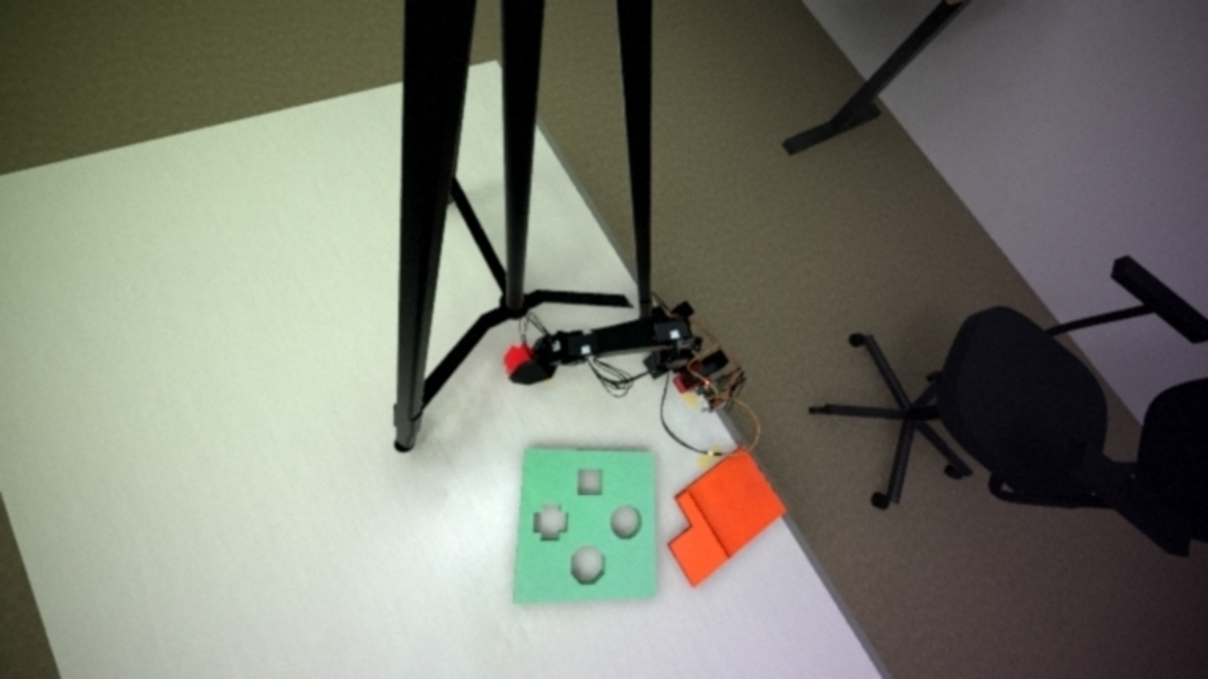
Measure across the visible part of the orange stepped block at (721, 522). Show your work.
Actual size: about 10.8 cm
Edges: (691, 482), (741, 548)
Apparent size = sqrt((741 - 691)^2 + (548 - 482)^2) = 83 px
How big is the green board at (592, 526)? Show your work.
Actual size: about 17.1 cm
Edges: (519, 526), (653, 526)
Apparent size = 653 - 519 = 134 px
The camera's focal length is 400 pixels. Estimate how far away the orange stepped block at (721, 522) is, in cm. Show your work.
Depth = focal length * actual size / apparent size = 400 * 10.8 / 83 = 52.0 cm
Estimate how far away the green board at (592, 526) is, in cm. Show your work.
Depth = focal length * actual size / apparent size = 400 * 17.1 / 134 = 51.0 cm
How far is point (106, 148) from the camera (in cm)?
121.4
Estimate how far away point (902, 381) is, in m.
1.61
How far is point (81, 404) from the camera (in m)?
0.45
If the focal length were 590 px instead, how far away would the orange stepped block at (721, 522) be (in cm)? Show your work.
Depth = focal length * actual size / apparent size = 590 * 10.8 / 83 = 76.8 cm
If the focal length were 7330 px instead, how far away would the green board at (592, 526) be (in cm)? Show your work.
Depth = focal length * actual size / apparent size = 7330 * 17.1 / 134 = 935.4 cm
